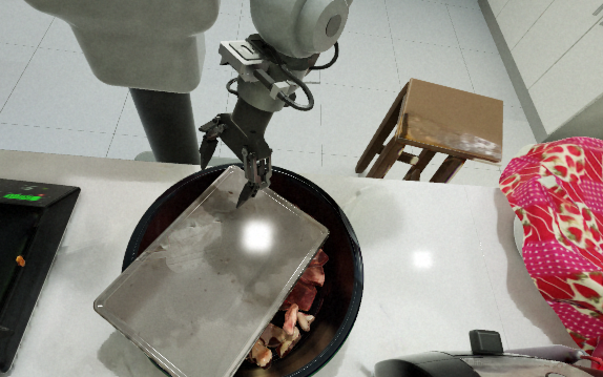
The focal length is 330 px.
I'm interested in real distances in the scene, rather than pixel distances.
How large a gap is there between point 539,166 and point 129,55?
2.835 feet

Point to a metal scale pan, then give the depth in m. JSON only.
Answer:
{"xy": [271, 243], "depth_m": 0.564}

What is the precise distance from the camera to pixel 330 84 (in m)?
2.229

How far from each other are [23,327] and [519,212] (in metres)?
0.945

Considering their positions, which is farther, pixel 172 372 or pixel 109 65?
pixel 109 65

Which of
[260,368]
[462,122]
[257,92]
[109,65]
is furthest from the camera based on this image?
[462,122]

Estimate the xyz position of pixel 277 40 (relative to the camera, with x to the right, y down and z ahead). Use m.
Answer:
(-0.024, -0.148, 0.337)

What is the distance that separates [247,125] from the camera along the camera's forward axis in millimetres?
429

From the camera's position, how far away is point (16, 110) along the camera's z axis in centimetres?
173.0

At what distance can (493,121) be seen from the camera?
1181 millimetres

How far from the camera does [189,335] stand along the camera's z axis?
47.3 cm

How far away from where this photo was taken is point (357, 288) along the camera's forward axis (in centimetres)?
56.0

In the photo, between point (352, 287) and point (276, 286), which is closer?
point (276, 286)

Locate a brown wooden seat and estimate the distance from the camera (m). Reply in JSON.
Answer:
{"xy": [434, 128], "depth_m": 1.114}

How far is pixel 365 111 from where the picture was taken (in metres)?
2.161

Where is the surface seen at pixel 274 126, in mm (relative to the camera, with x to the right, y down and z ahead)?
(-161, -362, 1975)

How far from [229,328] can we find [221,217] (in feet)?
0.589

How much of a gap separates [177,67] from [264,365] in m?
0.557

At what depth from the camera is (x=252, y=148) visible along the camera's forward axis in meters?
0.446
